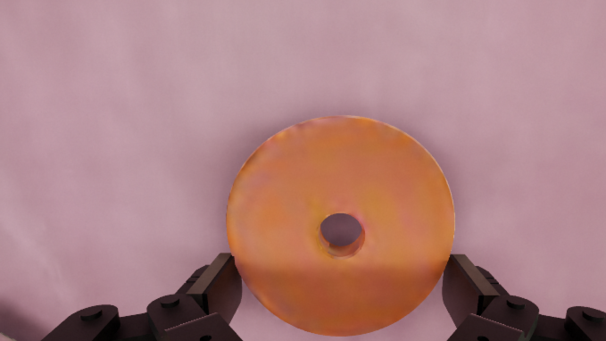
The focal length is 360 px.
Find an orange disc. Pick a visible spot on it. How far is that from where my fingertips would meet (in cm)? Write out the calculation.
Where the fingertips would meet: at (342, 269), depth ≈ 15.3 cm
Orange disc: at (318, 273), depth ≈ 13.9 cm
Ahead = object depth - fingertip depth = 13.9 - 15.3 = -1.4 cm
Right of the fingertips ≈ -0.9 cm
Down from the fingertips ≈ -0.1 cm
Straight-line distance = √(ahead² + right² + down²) = √((-1.4)² + (-0.9)² + (-0.1)²) = 1.7 cm
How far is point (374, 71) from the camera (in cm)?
14.5
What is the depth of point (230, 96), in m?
0.147
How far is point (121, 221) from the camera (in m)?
0.161
